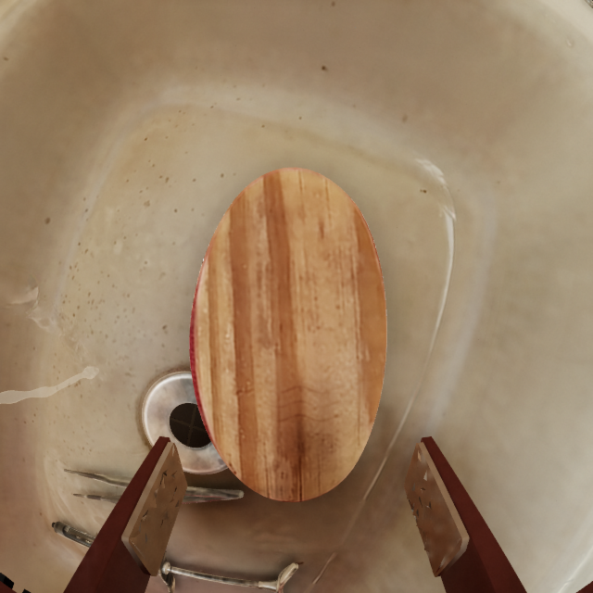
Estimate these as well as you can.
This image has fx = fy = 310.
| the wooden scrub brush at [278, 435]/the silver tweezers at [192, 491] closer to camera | the wooden scrub brush |
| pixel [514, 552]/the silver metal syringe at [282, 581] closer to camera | pixel [514, 552] |
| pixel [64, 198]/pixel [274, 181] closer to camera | pixel [274, 181] |
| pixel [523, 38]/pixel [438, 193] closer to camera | pixel [523, 38] |
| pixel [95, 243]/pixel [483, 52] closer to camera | pixel [483, 52] |
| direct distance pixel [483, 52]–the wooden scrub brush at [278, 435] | 7.0 inches |
